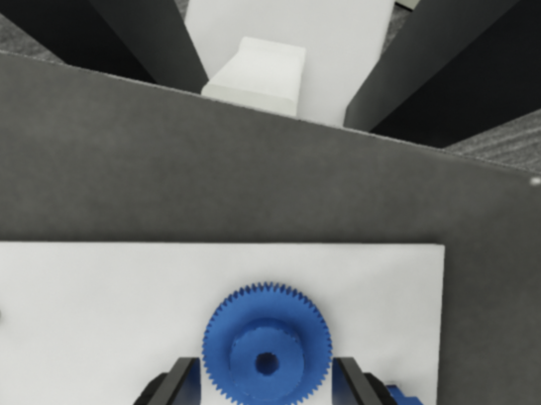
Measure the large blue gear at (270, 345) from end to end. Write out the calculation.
Real span ≈ 6.2 cm
Edge pixels: (209, 376), (323, 319)
Span in pixels = √((323 − 209)² + (376 − 319)²) = 127 px
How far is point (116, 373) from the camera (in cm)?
12.7
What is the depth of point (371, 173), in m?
0.126
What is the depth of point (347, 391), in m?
0.074
